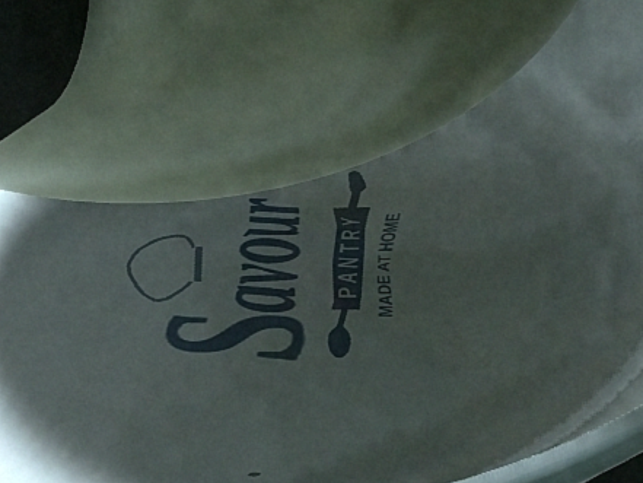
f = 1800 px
Compute the depth of pixel (312,324) in camera coordinates.
=> 30.0cm
What's the distance to pixel (305,178) from the camera position?
=> 24.0cm
Which one's further back, pixel (142,110) or pixel (557,342)?
=> pixel (557,342)
How far back from the lens is pixel (298,368)?
=> 29.1cm
What's the distance to pixel (449,238) from the camera position?
=> 31.8cm
If I'm looking through this camera, how far away is pixel (327,418)?
=> 28.1cm
